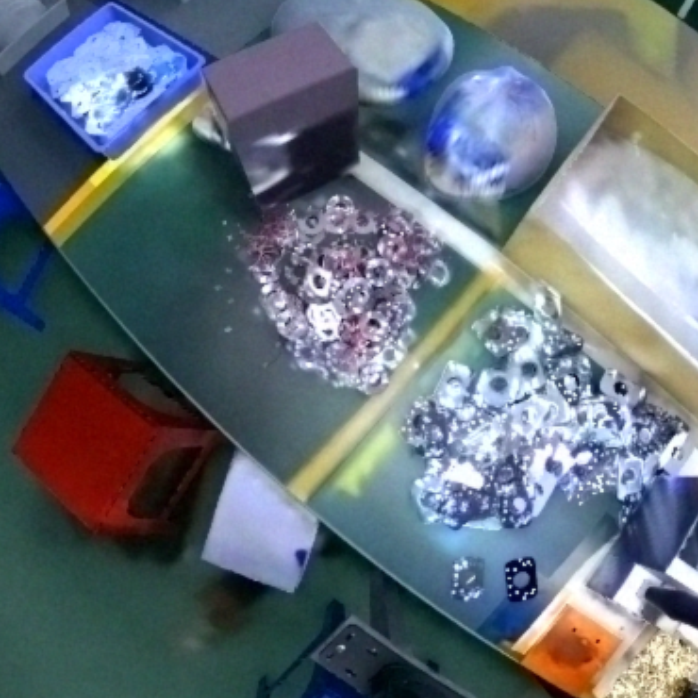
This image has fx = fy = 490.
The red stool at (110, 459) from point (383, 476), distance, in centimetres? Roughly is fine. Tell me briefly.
Around 61 cm, point to point.
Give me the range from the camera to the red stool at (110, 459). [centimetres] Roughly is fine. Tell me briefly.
Approximately 90 cm.
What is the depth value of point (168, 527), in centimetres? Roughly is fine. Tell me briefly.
122 cm, roughly.
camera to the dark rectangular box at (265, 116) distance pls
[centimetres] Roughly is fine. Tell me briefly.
Roughly 49 cm.
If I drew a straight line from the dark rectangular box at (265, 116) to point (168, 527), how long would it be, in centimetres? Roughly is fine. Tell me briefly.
Estimated: 112 cm.
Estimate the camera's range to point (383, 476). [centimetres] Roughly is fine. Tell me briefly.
Around 61 cm.
